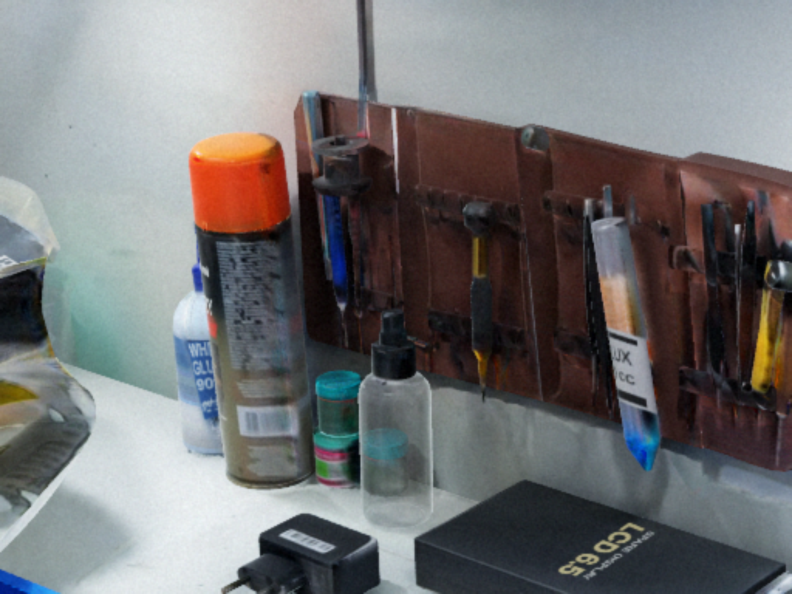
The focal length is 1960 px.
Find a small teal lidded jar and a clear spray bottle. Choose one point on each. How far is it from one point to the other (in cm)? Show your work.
Small teal lidded jar: at (344, 469), depth ~ 114.9 cm
Clear spray bottle: at (404, 480), depth ~ 108.8 cm
Offset across the image ~ 3.5 cm
Depth offset = 114.9 - 108.8 = 6.1 cm
Straight-line distance = sqrt(offset across the image**2 + depth offset**2) = sqrt(3.5**2 + 6.1**2) = 7.0 cm
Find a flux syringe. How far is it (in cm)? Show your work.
Position in the image: (644, 444)
Opposite edges: (608, 218), (648, 471)
Size in the image = sqrt((648 - 608)**2 + (471 - 218)**2) = 256 px
True size ~ 13.4 cm
Depth = focal length * true size / size in the image = 1960 * 13.4 / 256 = 102.6 cm
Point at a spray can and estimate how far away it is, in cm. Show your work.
Position in the image: (269, 368)
Opposite edges: (212, 359), (304, 348)
Size in the image = sqrt((304 - 212)**2 + (359 - 348)**2) = 93 px
True size ~ 5.4 cm
Depth = focal length * true size / size in the image = 1960 * 5.4 / 93 = 113.8 cm
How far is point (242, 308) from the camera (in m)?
1.115
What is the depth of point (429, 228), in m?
1.088
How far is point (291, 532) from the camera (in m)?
1.038
